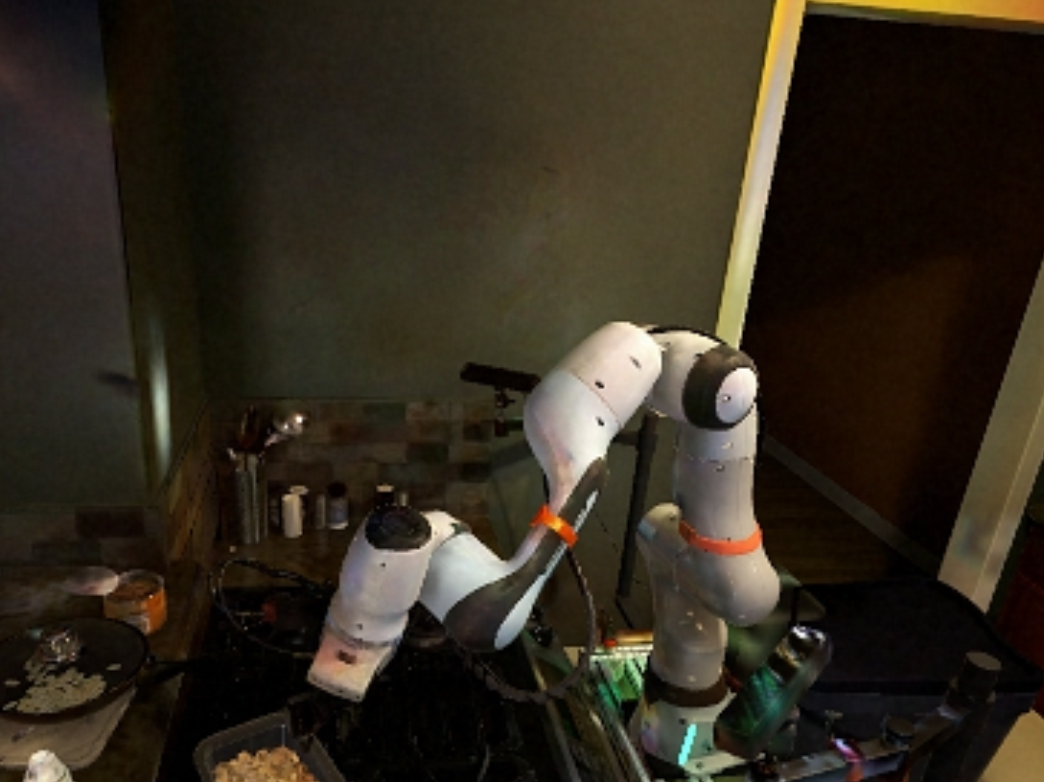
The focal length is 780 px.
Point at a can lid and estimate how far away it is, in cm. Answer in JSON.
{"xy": [90, 579], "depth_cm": 112.3}
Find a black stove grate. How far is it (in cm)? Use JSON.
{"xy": [343, 754], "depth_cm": 111.4}
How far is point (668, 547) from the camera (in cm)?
117.2
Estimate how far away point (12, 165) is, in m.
1.02
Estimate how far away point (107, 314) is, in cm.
111.1
